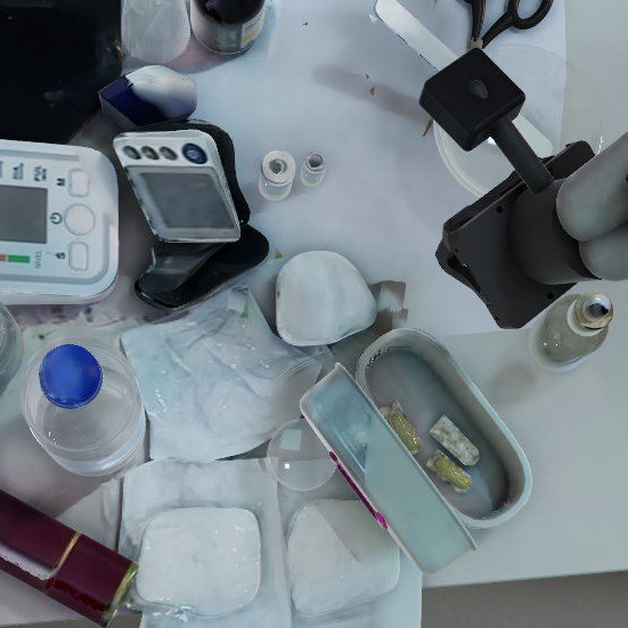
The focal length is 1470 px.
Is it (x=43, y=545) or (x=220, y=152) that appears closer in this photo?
(x=43, y=545)

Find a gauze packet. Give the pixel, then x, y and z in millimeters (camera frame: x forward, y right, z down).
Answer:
[228, 525], at (969, -56, 139)

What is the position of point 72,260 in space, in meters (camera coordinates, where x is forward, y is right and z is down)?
(0.968, -0.158, -0.035)

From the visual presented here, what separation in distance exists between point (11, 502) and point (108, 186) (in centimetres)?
21.8

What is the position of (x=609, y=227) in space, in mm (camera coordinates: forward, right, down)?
(756, 152, -44)

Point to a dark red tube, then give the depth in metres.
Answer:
[6,519], 0.925 metres

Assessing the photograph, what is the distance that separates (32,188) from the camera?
969 millimetres

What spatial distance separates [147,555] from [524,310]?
313mm

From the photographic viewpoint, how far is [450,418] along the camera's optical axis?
1004mm

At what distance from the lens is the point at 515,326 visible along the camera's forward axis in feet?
2.657

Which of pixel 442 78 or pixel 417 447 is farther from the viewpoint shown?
pixel 417 447

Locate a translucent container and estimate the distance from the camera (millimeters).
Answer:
[399,481], 890 millimeters

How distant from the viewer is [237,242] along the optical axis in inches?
39.61

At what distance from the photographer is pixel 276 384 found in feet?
3.263

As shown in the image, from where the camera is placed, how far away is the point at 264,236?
1012mm

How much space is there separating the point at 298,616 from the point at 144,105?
0.356 meters

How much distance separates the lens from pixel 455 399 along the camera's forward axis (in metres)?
1.007

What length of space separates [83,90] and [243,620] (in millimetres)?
374

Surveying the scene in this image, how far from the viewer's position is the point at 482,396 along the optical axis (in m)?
0.971

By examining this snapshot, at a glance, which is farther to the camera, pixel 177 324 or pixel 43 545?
pixel 177 324
